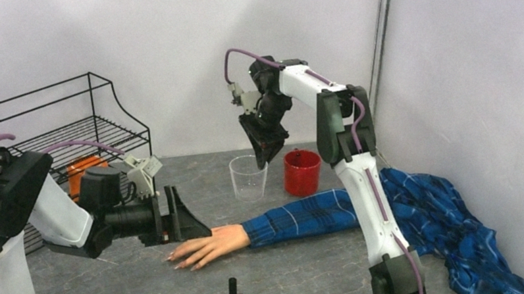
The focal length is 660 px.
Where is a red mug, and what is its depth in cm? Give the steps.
Location: (303, 171)
Opposite edges: (302, 150), (302, 196)
Apparent size = 196 - 150 = 46 px
Physical size ~ 11.6 cm
Distance from the camera = focal length * physical size / apparent size = 660 * 11.6 / 46 = 166.4 cm
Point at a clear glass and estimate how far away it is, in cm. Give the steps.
Location: (255, 179)
Opposite edges: (248, 155), (248, 201)
Apparent size = 201 - 155 = 46 px
Physical size ~ 10.9 cm
Distance from the camera = focal length * physical size / apparent size = 660 * 10.9 / 46 = 156.4 cm
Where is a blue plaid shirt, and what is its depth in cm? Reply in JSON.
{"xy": [485, 276], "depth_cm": 129.9}
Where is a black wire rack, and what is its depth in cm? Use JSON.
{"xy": [126, 112], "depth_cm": 147.6}
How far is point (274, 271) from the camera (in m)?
1.335
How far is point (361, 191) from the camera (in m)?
1.161
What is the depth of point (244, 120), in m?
1.472
